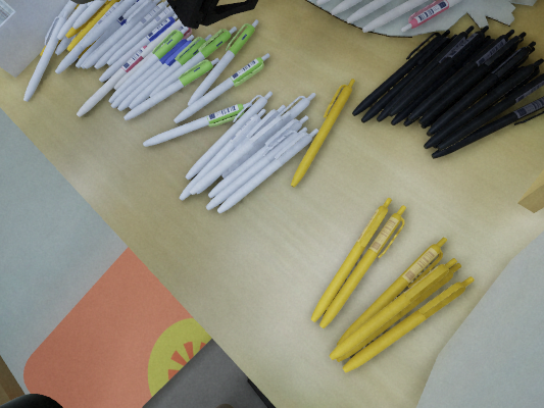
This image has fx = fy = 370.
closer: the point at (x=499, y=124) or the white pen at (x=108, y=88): point at (x=499, y=124)
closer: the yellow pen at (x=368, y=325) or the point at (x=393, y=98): yellow pen at (x=368, y=325)
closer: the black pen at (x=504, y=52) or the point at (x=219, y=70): black pen at (x=504, y=52)
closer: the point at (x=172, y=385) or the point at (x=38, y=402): point at (x=38, y=402)
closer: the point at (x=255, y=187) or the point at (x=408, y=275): point at (x=408, y=275)
